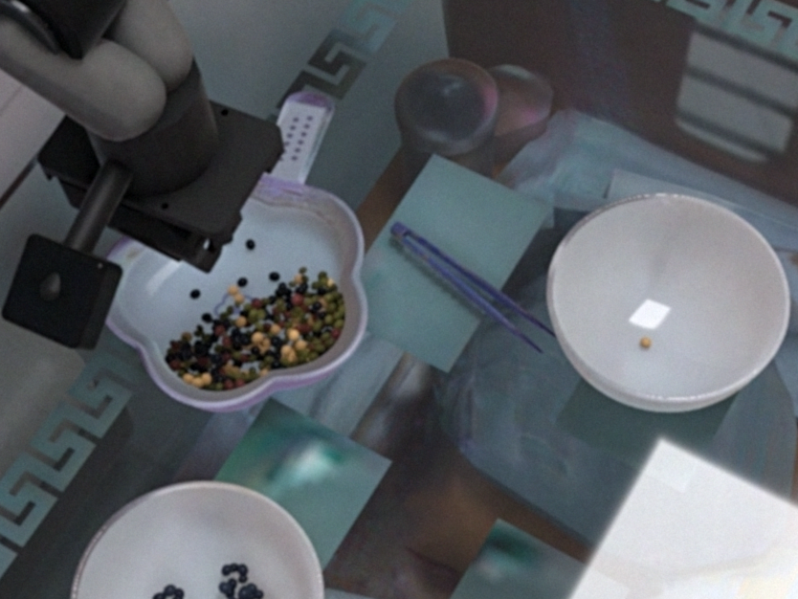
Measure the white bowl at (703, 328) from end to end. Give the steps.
Real span ≈ 12.2 cm
Edges: (584, 218), (748, 382)
Apparent span = sqrt((748 - 584)^2 + (382 - 218)^2) = 232 px
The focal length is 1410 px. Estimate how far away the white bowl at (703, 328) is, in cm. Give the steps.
Distance = focal length * real span / apparent span = 1410 * 12.2 / 232 = 74.1 cm
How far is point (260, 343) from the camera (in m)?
0.784
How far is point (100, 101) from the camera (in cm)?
59.0
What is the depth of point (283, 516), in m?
0.685
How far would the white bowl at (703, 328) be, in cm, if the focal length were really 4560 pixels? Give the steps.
Distance = focal length * real span / apparent span = 4560 * 12.2 / 232 = 239.8 cm
